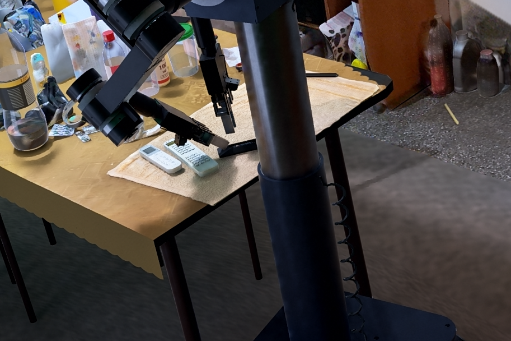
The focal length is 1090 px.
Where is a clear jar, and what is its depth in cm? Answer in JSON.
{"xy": [185, 65], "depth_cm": 314.5}
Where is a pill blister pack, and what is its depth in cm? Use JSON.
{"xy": [56, 129], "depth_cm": 298.1}
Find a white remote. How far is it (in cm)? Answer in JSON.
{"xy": [204, 167], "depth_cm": 268.2}
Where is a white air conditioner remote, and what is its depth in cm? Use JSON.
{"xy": [160, 158], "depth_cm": 275.1}
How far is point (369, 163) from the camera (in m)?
4.12
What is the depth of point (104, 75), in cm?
319.7
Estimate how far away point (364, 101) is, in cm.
289.0
